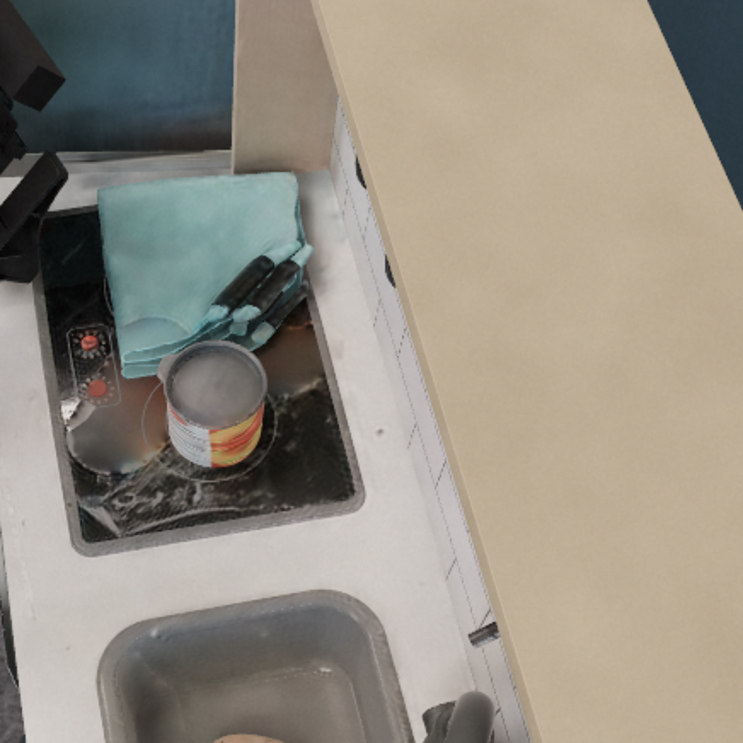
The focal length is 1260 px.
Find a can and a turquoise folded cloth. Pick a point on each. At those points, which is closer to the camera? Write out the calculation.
Can: at (239, 438), depth ≈ 80.9 cm
Turquoise folded cloth: at (222, 230), depth ≈ 90.0 cm
Compare the depths: 80.9 < 90.0
Answer: can
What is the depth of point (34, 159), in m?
0.928
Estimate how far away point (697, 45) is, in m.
1.023
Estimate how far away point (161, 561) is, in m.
0.812
